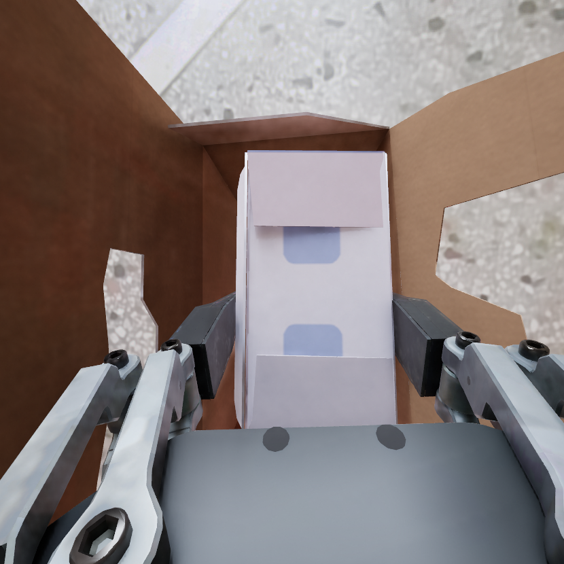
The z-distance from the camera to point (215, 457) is 4.4 centimeters.
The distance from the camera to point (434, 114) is 17.1 centimeters.
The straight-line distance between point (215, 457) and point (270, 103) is 43.7 centimeters.
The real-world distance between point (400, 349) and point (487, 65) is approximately 49.9 centimeters.
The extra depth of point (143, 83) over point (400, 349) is 4.3 centimeters.
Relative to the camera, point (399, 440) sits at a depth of 4.4 centimeters.
